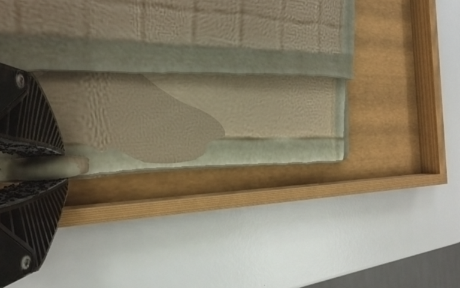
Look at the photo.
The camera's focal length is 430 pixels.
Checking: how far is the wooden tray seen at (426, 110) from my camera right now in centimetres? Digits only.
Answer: 33.5
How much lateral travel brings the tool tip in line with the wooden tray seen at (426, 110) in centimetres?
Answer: 22.8 to the right
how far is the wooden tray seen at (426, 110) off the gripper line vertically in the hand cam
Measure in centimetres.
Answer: 4.1 up
